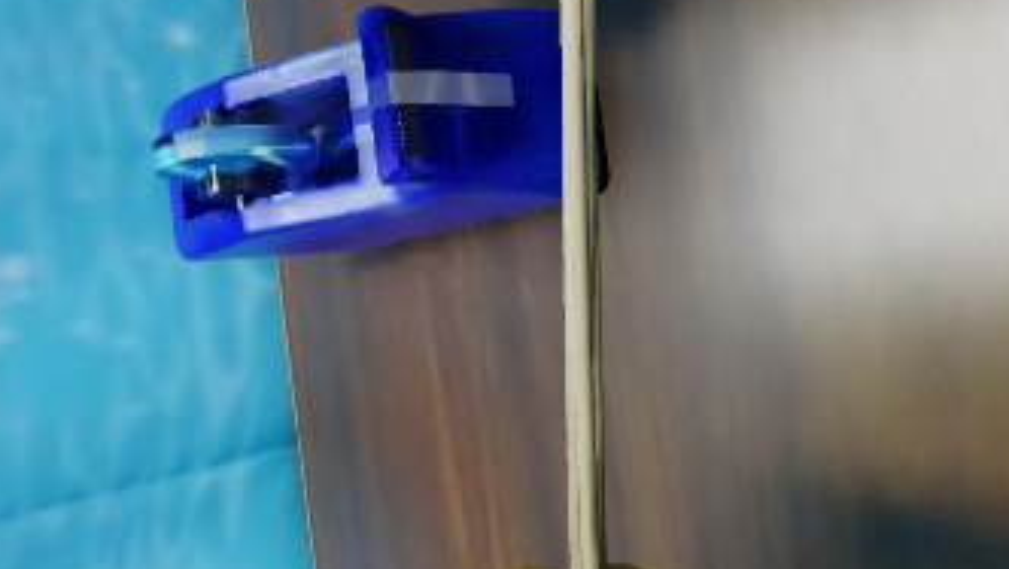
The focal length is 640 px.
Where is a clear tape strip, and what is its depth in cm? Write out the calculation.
Location: (451, 83)
Opposite edges: (389, 85), (513, 90)
Size in the image = √((513 − 389)² + (90 − 85)²) = 124 px
Actual size ≈ 2.9 cm
Depth = focal length × actual size / size in the image = 640 × 2.9 / 124 = 15.0 cm
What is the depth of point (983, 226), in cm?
12.7
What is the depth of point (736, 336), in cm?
16.4
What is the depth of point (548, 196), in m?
0.182
